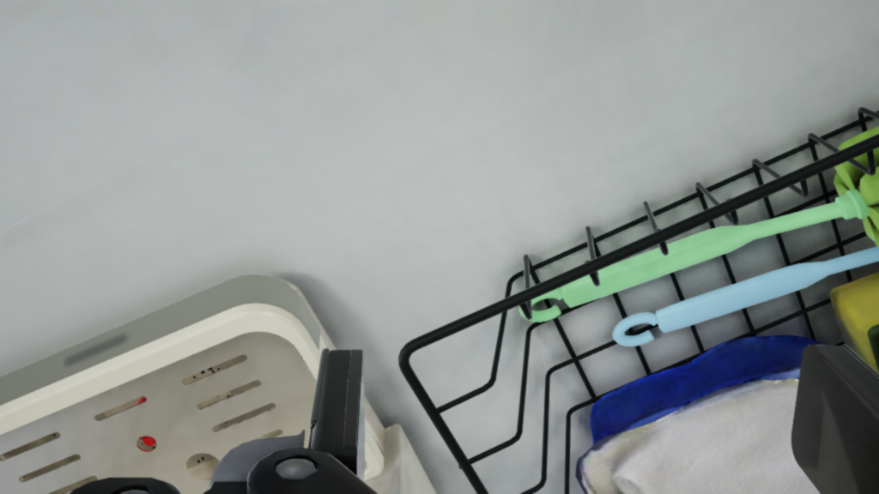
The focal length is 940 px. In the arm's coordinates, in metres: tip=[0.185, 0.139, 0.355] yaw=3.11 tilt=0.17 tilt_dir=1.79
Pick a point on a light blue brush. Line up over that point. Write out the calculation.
Light blue brush: pixel (781, 282)
Where the gripper would land: (449, 26)
Error right in the image ≈ 0.158 m
Error up in the image ≈ -0.113 m
Image right, in the arm's axes = (cos(yaw), sin(yaw)) = (cos(3.11), sin(3.11)) = (-1.000, 0.032)
Image up, in the arm's axes = (-sin(yaw), cos(yaw)) = (-0.032, -1.000)
Move = error right · image right + error up · image up = 0.158 · (-1.000, 0.032) + (-0.113) · (-0.032, -1.000) = (-0.154, 0.118) m
Target = tip + move = (0.185, 0.139) + (-0.154, 0.118) = (0.031, 0.257) m
Length of the move = √((-0.154)² + 0.118²) = 0.194 m
Lined up already (within 0.02 m)? 0.194 ≥ 0.02, so no
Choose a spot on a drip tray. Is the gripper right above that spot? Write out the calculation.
Drip tray: pixel (98, 356)
Where the gripper would land: (449, 26)
Error right in the image ≈ -0.154 m
Error up in the image ≈ -0.139 m
Image right, in the arm's axes = (cos(yaw), sin(yaw)) = (cos(3.11), sin(3.11)) = (-1.000, 0.032)
Image up, in the arm's axes = (-sin(yaw), cos(yaw)) = (-0.032, -1.000)
Move = error right · image right + error up · image up = -0.154 · (-1.000, 0.032) + (-0.139) · (-0.032, -1.000) = (0.158, 0.134) m
Target = tip + move = (0.185, 0.139) + (0.158, 0.134) = (0.343, 0.273) m
Length of the move = √(0.158² + 0.134²) = 0.207 m
Lined up (within 0.02 m)? 0.207 ≥ 0.02, so no
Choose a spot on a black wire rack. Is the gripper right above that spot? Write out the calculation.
Black wire rack: pixel (731, 215)
Where the gripper would land: (449, 26)
Error right in the image ≈ 0.103 m
Error up in the image ≈ -0.052 m
Image right, in the arm's axes = (cos(yaw), sin(yaw)) = (cos(3.11), sin(3.11)) = (-1.000, 0.032)
Image up, in the arm's axes = (-sin(yaw), cos(yaw)) = (-0.032, -1.000)
Move = error right · image right + error up · image up = 0.103 · (-1.000, 0.032) + (-0.052) · (-0.032, -1.000) = (-0.101, 0.055) m
Target = tip + move = (0.185, 0.139) + (-0.101, 0.055) = (0.084, 0.194) m
Length of the move = √((-0.101)² + 0.055²) = 0.115 m
Lined up (within 0.02 m)? 0.115 ≥ 0.02, so no
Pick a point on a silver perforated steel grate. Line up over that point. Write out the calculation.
Silver perforated steel grate: pixel (81, 436)
Where the gripper would land: (449, 26)
Error right in the image ≈ -0.164 m
Error up in the image ≈ -0.176 m
Image right, in the arm's axes = (cos(yaw), sin(yaw)) = (cos(3.11), sin(3.11)) = (-1.000, 0.032)
Image up, in the arm's axes = (-sin(yaw), cos(yaw)) = (-0.032, -1.000)
Move = error right · image right + error up · image up = -0.164 · (-1.000, 0.032) + (-0.176) · (-0.032, -1.000) = (0.170, 0.171) m
Target = tip + move = (0.185, 0.139) + (0.170, 0.171) = (0.355, 0.310) m
Length of the move = √(0.170² + 0.171²) = 0.241 m
Lined up already (within 0.02 m)? 0.241 ≥ 0.02, so no
